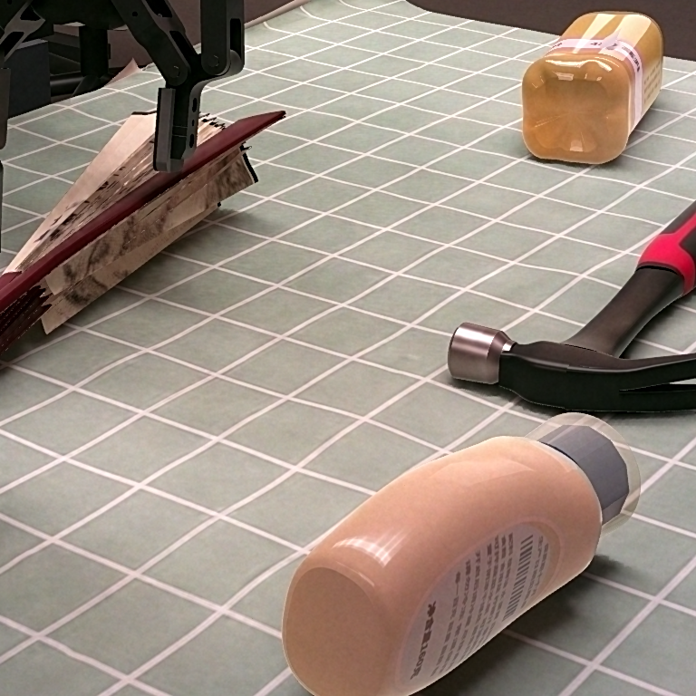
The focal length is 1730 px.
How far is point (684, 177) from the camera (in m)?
0.98
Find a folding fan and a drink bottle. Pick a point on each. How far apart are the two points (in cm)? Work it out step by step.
Folding fan: pixel (103, 199), depth ≈ 81.4 cm
Drink bottle: pixel (577, 96), depth ≈ 98.8 cm
Gap in the image plane ≈ 25.7 cm
Depth gap = 98.8 - 81.4 = 17.4 cm
Straight-line distance = sqrt(gap in the image plane^2 + depth gap^2) = sqrt(25.7^2 + 17.4^2) = 31.0 cm
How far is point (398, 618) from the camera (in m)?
0.49
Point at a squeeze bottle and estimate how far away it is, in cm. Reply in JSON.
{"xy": [458, 508], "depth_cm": 50.9}
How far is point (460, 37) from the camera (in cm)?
125.3
